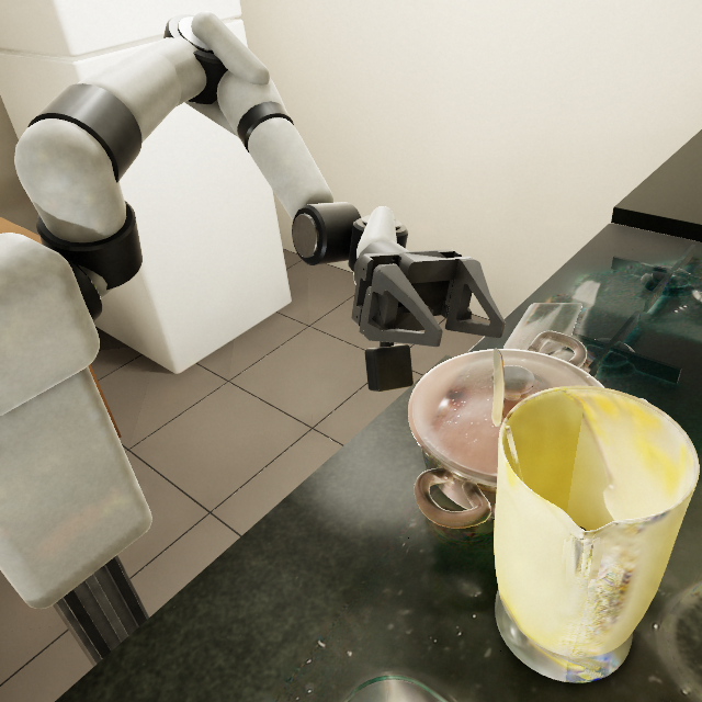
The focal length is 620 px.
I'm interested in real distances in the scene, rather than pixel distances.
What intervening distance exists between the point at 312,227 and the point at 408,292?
191 mm

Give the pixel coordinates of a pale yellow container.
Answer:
[579,564]

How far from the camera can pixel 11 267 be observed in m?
0.550

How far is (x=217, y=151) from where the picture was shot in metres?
2.243

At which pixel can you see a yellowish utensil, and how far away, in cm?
(495, 416), 46.8 cm

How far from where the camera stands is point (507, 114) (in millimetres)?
2064

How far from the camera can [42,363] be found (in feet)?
1.915

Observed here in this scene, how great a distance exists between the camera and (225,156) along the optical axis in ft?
7.464

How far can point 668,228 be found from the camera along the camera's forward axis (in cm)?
121.7

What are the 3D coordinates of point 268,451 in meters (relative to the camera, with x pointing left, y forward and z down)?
(0.275, 2.067, 0.334)

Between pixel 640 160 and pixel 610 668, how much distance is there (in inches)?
66.82

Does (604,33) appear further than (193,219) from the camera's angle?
No

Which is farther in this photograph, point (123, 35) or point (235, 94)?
point (123, 35)

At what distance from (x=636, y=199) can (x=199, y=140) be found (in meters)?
1.487

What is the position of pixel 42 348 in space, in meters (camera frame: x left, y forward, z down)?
(0.287, 0.579, -0.003)

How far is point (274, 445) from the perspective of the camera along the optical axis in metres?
2.085

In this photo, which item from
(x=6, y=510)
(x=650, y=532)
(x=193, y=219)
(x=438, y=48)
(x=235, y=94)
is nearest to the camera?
(x=650, y=532)

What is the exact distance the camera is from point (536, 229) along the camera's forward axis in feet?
7.248

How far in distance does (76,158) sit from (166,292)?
5.870 feet
